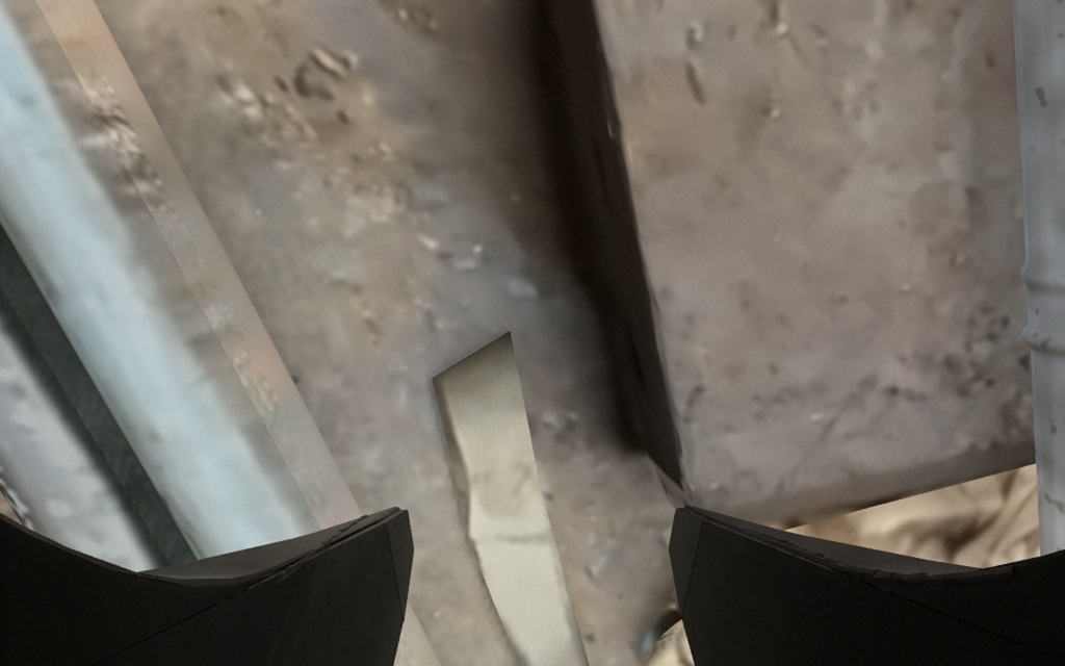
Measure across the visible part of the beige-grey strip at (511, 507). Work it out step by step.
Real span: about 2.9 cm
Endpoints: (464, 518), (543, 500)
Span in the image = sqrt((543 - 464)^2 + (518 - 500)^2) = 81 px
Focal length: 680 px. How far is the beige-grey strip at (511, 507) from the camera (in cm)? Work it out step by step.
Depth = focal length * real span / span in the image = 680 * 2.9 / 81 = 24.3 cm
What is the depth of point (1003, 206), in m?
0.19
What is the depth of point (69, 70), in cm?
17.1
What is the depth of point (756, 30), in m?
0.18
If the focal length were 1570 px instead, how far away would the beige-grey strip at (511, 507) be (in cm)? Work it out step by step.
Depth = focal length * real span / span in the image = 1570 * 2.9 / 81 = 56.2 cm
